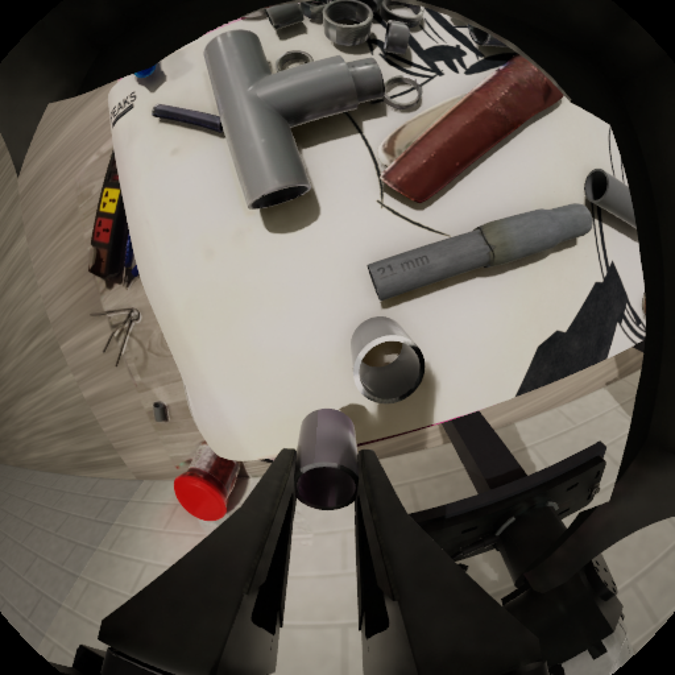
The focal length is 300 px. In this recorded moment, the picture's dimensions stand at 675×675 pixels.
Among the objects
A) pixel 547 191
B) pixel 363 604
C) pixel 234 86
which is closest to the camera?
pixel 363 604

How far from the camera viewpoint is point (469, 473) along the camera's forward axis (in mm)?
304

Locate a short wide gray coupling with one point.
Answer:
(392, 380)

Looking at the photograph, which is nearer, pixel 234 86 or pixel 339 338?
pixel 234 86

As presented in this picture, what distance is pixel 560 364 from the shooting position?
184 mm

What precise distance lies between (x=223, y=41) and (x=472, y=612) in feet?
0.75

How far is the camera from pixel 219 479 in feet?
1.53

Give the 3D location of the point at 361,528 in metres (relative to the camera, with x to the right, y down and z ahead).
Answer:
(0.008, 0.059, 0.080)

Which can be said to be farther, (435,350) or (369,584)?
(435,350)

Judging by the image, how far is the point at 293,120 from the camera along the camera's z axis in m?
0.12

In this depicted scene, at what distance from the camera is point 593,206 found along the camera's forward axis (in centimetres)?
14.8

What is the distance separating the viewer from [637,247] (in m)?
0.15

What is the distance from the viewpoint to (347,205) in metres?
0.16

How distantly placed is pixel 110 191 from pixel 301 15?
0.46 m

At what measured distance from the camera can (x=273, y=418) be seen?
19.6cm

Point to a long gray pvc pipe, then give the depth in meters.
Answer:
[406, 273], 0.145 meters

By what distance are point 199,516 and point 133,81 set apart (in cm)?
60.5

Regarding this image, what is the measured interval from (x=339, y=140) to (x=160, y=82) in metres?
0.14

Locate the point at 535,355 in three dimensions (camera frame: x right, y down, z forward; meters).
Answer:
(0.142, 0.013, 0.182)
